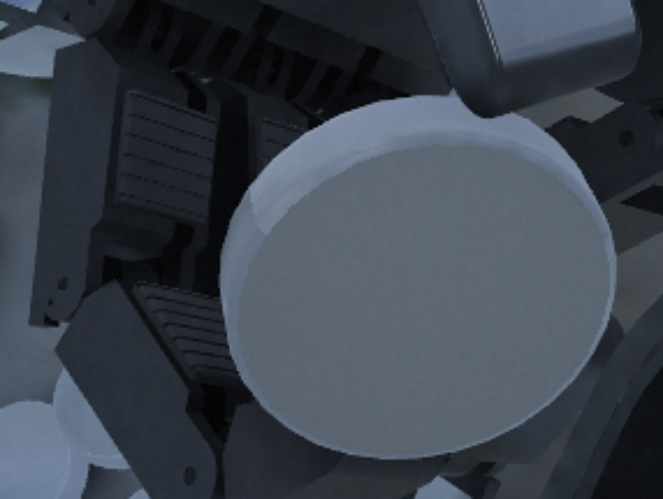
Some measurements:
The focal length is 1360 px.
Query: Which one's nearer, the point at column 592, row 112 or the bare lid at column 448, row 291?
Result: bare lid at column 448, row 291
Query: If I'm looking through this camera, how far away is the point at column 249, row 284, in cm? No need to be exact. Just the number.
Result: 17
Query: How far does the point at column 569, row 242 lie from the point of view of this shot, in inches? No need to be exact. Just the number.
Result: 7
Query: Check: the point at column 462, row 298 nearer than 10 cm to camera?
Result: no
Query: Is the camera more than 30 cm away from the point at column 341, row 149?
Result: no
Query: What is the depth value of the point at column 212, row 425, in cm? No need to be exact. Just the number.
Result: 23
